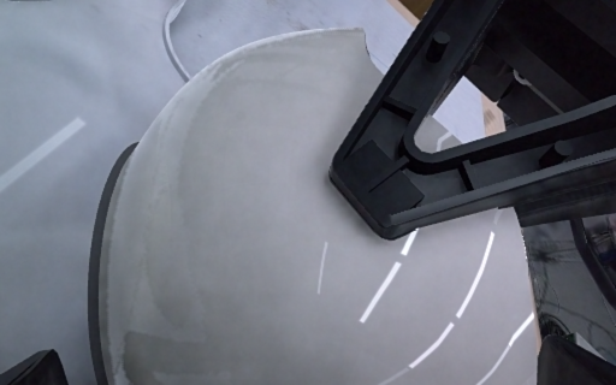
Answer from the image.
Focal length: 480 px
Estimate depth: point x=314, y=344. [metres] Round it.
Roughly 0.07 metres from the viewpoint.

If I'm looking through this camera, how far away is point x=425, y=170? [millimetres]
I'd say 70 millimetres.

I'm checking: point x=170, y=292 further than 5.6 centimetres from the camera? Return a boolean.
True

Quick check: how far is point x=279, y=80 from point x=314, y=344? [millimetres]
Close to 47 millimetres.

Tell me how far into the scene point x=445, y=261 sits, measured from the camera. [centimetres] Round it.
Around 7 centimetres.

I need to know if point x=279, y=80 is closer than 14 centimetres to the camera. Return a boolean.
True

